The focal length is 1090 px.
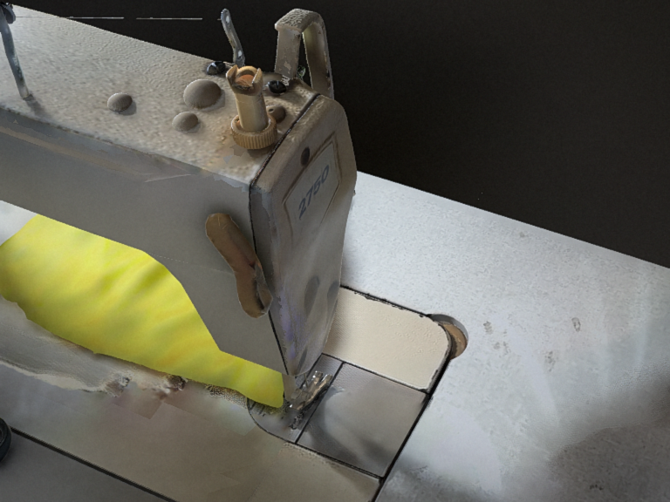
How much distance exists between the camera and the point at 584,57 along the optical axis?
81.91 inches

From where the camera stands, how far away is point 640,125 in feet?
6.382

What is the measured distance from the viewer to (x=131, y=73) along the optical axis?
52.5 centimetres

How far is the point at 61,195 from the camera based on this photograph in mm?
530

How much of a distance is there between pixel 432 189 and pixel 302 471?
126.8 cm

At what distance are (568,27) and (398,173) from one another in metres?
0.524

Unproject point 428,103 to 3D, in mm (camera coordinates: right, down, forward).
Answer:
(173, -273, 2015)

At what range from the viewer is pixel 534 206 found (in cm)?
182.7

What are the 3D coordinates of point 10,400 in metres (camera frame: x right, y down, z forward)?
(-0.202, 0.093, 0.678)

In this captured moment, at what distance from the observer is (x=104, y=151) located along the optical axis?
19.67 inches

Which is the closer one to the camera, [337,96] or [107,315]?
[107,315]

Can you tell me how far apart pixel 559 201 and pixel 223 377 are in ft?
4.104

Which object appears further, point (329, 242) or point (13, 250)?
point (13, 250)

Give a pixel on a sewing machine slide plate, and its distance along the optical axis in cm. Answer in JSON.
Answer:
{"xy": [384, 407], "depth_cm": 66.0}

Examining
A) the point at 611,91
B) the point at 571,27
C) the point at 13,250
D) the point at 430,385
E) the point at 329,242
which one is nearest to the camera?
the point at 329,242

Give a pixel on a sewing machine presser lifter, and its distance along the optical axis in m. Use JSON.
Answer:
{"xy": [247, 288], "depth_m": 0.500}

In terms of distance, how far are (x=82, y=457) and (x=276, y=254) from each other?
22.9 cm

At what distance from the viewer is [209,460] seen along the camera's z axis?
0.642 m

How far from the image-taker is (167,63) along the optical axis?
20.82 inches
